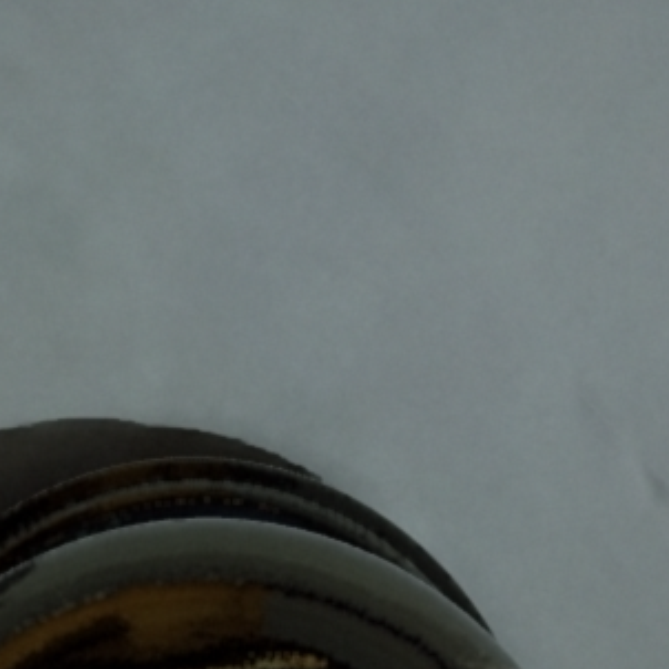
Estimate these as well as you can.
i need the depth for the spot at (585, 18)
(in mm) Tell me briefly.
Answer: The distance between the lens and the spot at (585, 18) is 146 millimeters.
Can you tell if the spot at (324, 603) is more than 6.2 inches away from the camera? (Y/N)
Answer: N.
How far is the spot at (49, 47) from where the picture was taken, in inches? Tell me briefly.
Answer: In camera coordinates, the spot at (49, 47) has a depth of 5.3 inches.
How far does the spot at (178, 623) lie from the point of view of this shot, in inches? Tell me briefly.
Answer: The camera is separated from the spot at (178, 623) by 2.9 inches.
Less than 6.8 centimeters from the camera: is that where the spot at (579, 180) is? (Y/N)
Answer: N.
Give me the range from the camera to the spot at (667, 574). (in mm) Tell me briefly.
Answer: The range from the camera to the spot at (667, 574) is 137 millimeters.
